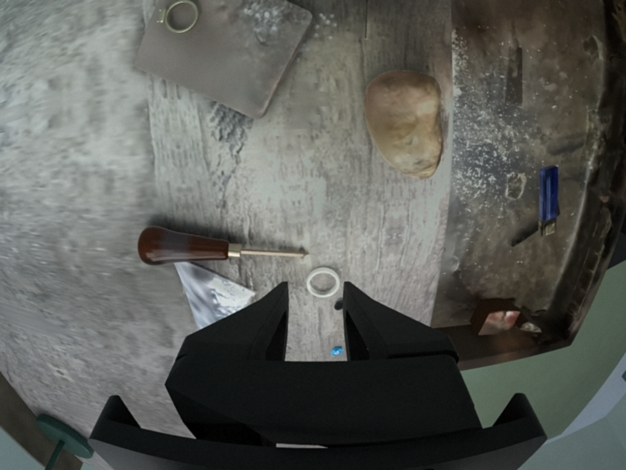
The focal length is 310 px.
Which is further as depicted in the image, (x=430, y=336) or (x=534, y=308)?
(x=534, y=308)

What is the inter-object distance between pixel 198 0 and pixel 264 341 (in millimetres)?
153

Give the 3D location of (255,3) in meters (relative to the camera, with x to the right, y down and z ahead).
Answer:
(-0.027, -0.109, 0.119)

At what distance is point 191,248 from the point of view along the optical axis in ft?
0.56

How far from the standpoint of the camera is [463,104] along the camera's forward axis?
24.5cm

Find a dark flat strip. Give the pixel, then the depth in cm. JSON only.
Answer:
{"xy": [515, 98], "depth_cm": 23.9}

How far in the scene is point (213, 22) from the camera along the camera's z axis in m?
0.12

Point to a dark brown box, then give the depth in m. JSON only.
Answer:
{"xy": [506, 314], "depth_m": 0.314}

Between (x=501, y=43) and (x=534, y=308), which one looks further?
(x=534, y=308)

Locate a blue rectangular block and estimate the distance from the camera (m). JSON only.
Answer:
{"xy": [546, 194], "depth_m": 0.270}

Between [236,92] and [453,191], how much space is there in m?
0.22

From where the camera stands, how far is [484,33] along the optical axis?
0.708 ft

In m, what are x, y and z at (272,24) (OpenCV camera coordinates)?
(-0.019, -0.098, 0.124)

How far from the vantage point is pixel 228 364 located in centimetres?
6.7

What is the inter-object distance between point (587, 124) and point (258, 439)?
0.42 m

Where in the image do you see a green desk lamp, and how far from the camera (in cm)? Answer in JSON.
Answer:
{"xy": [74, 440], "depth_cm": 32.0}

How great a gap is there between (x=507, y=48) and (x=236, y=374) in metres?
0.33

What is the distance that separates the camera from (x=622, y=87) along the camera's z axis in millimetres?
199

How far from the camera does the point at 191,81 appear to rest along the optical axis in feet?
0.44

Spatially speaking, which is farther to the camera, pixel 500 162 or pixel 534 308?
pixel 534 308

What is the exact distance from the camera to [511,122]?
0.823ft

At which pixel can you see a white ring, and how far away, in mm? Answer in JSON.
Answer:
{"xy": [311, 290], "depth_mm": 200}
